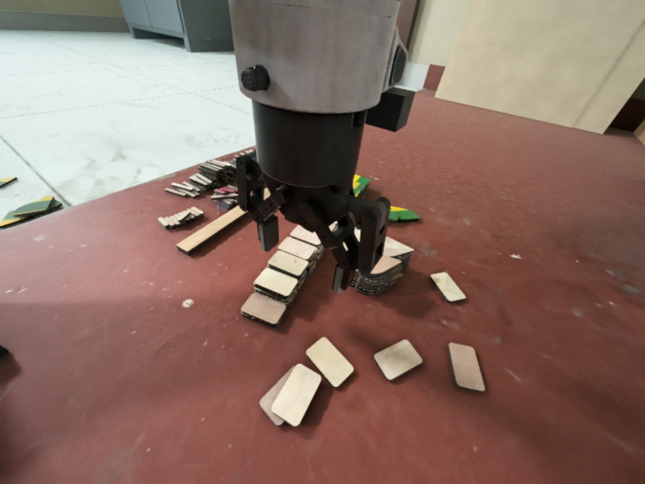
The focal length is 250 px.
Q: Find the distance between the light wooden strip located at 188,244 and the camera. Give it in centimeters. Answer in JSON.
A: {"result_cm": 37.1}
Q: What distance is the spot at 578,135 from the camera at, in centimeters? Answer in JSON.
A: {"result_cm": 101.9}
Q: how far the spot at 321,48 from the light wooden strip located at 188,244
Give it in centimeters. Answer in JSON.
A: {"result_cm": 33.6}
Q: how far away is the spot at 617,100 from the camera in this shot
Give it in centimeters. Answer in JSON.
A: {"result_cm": 100.7}
